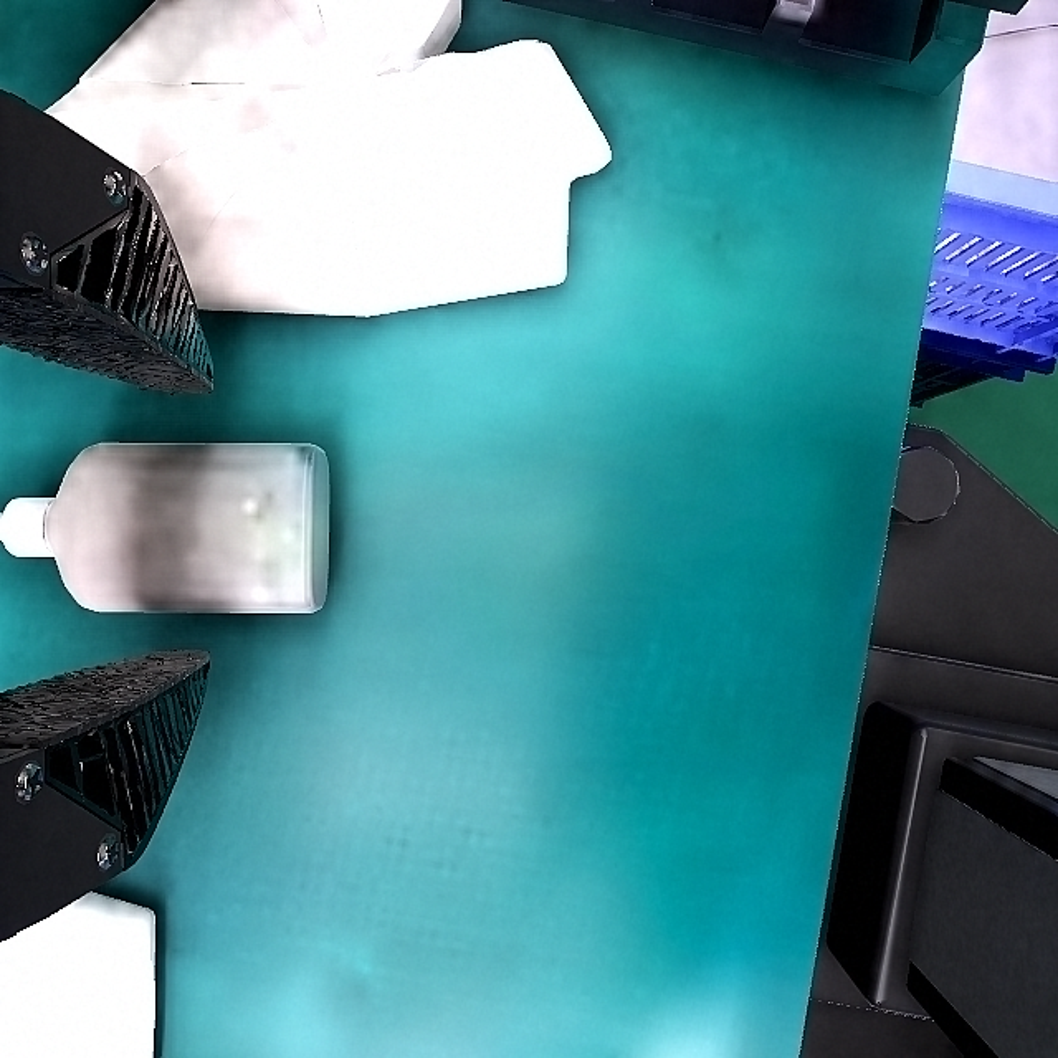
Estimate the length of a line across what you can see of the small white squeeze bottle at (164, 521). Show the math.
True size ≈ 3.5 cm
Edge pixels: (164, 443), (164, 611)
Size in the image = 611 − 443 = 168 px
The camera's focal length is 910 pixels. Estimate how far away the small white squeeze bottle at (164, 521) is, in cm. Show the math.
Distance = focal length × true size ÷ size in the image = 910 × 3.5 ÷ 168 = 19.0 cm
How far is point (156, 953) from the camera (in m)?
0.203
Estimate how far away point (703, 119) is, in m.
0.205
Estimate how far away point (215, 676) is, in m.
0.204
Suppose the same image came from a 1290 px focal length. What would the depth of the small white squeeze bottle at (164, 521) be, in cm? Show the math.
Distance = focal length × true size ÷ size in the image = 1290 × 3.5 ÷ 168 = 26.9 cm
